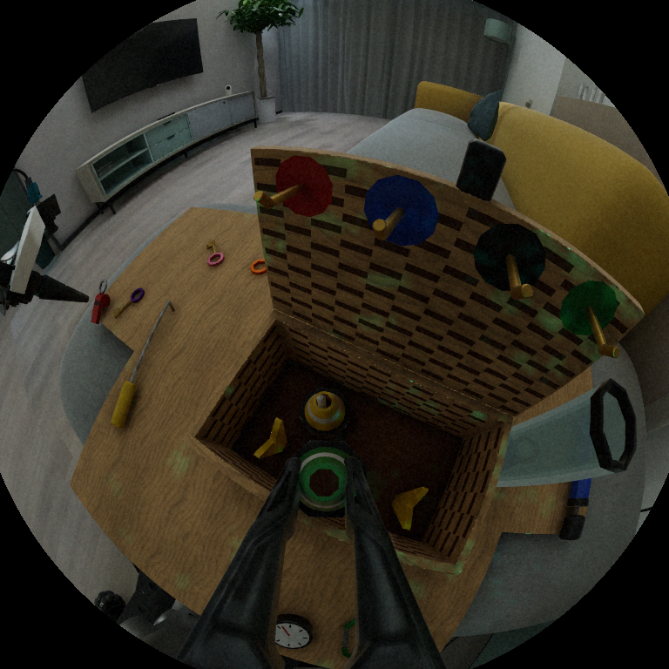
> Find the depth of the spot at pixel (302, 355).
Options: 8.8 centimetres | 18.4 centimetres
18.4 centimetres
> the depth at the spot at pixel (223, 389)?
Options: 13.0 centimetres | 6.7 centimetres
13.0 centimetres
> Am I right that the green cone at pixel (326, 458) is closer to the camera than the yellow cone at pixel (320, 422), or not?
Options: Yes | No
Yes
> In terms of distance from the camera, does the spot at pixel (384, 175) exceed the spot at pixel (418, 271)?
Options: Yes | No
No
